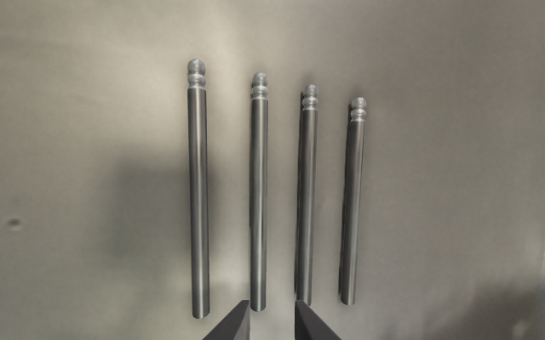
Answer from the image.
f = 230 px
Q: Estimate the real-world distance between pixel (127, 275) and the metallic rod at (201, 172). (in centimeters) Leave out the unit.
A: 7.0
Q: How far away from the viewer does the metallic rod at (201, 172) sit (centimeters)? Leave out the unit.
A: 12.1
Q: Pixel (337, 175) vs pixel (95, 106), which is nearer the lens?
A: pixel (95, 106)
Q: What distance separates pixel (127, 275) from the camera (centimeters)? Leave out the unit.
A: 12.5
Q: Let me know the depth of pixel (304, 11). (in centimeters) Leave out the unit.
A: 13.8
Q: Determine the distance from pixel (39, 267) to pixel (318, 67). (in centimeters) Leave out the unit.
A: 18.5
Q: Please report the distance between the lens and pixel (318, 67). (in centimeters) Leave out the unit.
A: 14.5
